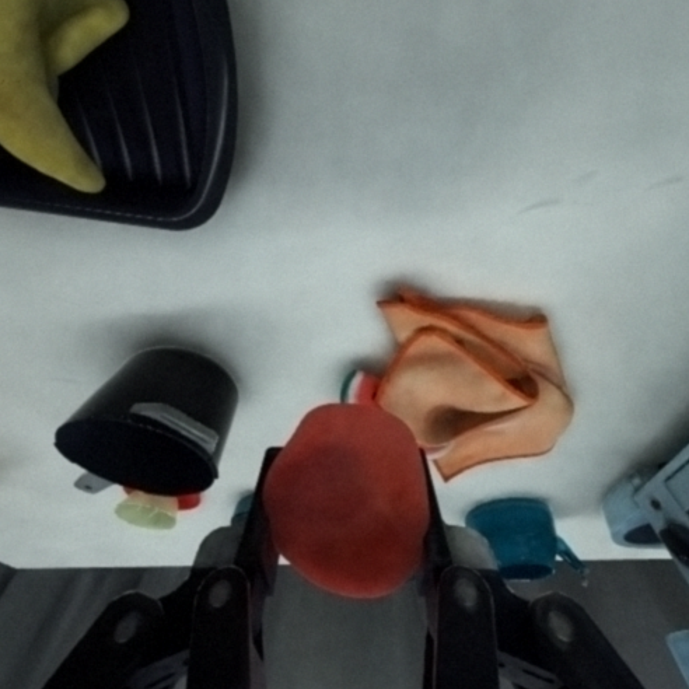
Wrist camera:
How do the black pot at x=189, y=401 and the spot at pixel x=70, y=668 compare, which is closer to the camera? spot at pixel x=70, y=668
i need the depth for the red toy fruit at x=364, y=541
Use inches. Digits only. 3.0
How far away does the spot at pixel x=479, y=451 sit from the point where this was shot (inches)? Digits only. 14.1
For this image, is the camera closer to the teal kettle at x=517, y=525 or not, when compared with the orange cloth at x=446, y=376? No.
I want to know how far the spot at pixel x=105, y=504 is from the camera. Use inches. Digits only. 20.0
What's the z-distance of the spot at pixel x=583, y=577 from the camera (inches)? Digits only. 16.9
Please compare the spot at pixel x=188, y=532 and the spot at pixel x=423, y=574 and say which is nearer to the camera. spot at pixel x=423, y=574
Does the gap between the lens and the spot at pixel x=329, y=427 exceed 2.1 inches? Yes.
